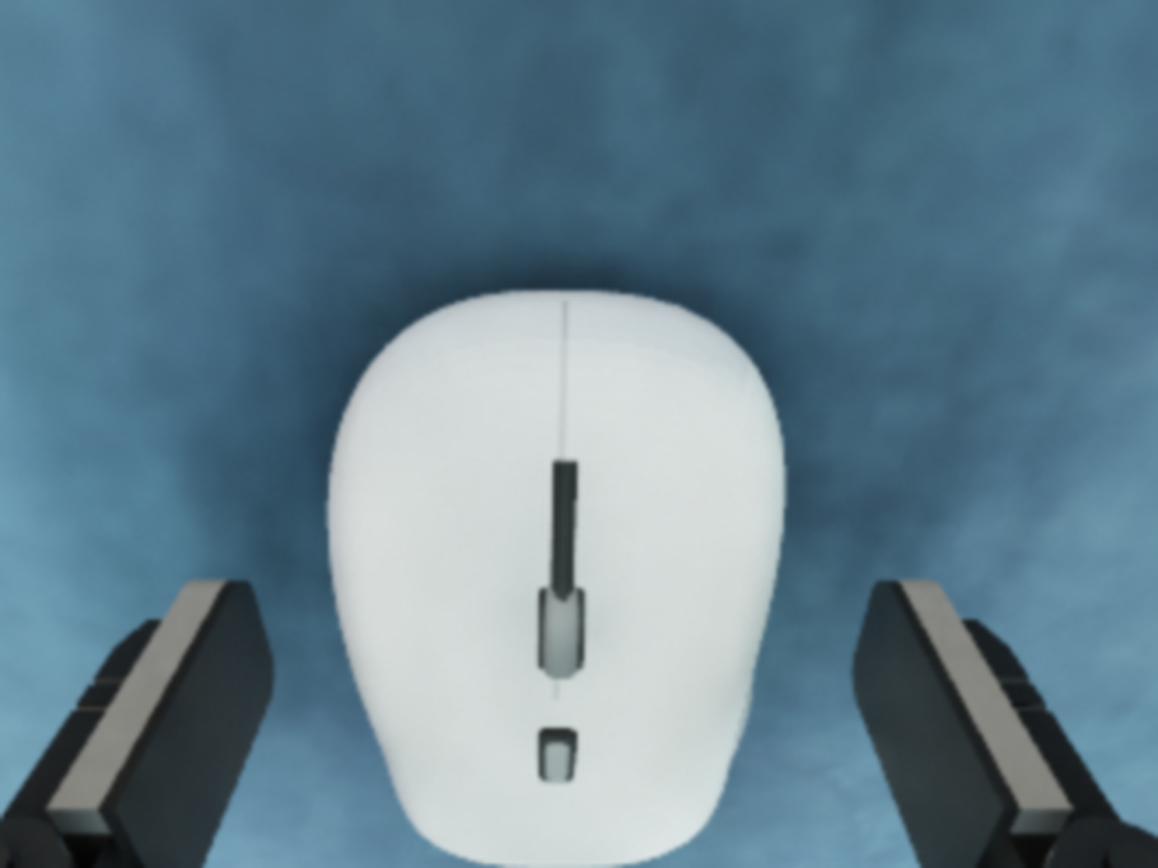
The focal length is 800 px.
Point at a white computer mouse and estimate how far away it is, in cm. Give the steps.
Location: (572, 488)
Endpoints: (332, 579), (772, 579)
Span in the image = 772 - 332 = 440 px
Physical span ≈ 5.4 cm
Distance = focal length × physical span / span in the image = 800 × 5.4 / 440 = 9.8 cm
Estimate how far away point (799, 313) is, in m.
0.10
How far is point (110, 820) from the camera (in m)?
0.08
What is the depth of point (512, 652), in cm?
9.6
